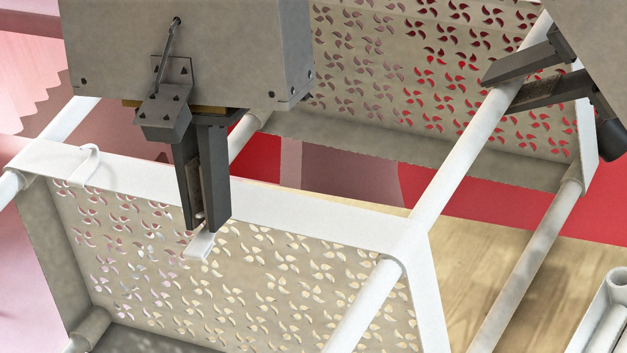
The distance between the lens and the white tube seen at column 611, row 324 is 1.2 metres.
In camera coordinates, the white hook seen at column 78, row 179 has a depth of 1.1 metres.
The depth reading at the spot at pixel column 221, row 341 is 1.3 metres.
